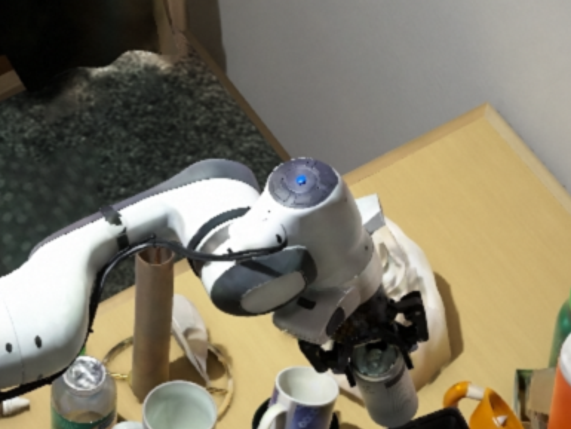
Q1. So how much further back is pixel column 276, row 361 than pixel column 362, row 242, then? Roughly is fine.
A1. About 85 cm.

Q2. So how much further back is pixel column 292, row 397 than pixel column 270, row 190, then? Roughly is fine.
A2. About 77 cm.

Q3. So how much further back is pixel column 212, row 389 than pixel column 258, row 211, then? Roughly is fine.
A3. About 87 cm.

Q4. What's the depth to pixel column 496, row 410? Roughly is fine.
A4. I'd say 492 cm.

